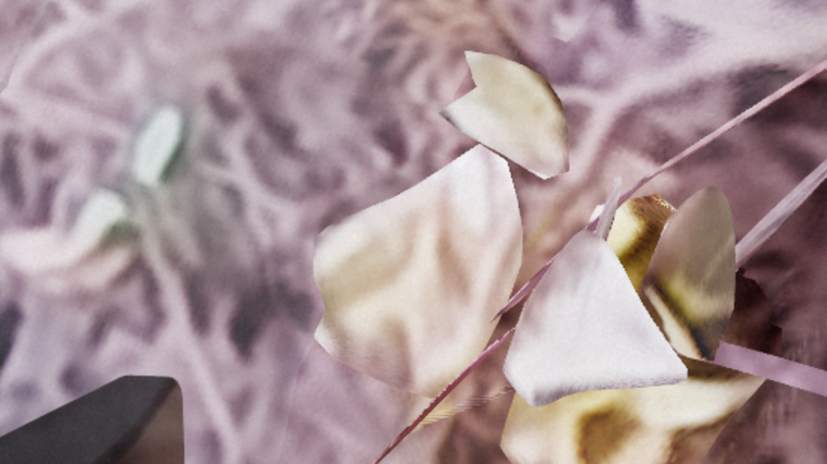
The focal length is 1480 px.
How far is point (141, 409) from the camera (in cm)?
9.7
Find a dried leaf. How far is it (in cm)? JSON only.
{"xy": [513, 129], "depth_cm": 21.0}
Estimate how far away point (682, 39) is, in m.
0.205
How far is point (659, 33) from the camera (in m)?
0.210
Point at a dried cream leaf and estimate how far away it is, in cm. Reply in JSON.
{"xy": [427, 322], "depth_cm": 20.5}
